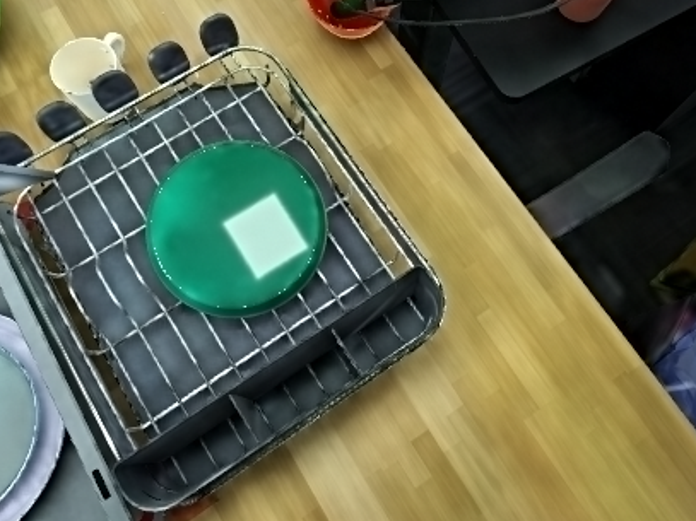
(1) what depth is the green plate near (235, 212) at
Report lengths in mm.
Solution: Approx. 651 mm
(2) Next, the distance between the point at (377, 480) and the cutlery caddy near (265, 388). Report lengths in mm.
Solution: Approx. 152 mm
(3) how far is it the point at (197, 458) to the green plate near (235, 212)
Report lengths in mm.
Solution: Approx. 235 mm
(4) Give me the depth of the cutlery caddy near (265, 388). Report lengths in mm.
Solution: Approx. 633 mm
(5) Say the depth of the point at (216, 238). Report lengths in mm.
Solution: Approx. 648 mm
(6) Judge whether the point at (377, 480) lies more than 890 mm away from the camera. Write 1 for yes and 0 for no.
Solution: 0
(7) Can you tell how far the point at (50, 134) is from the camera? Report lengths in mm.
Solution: Approx. 648 mm
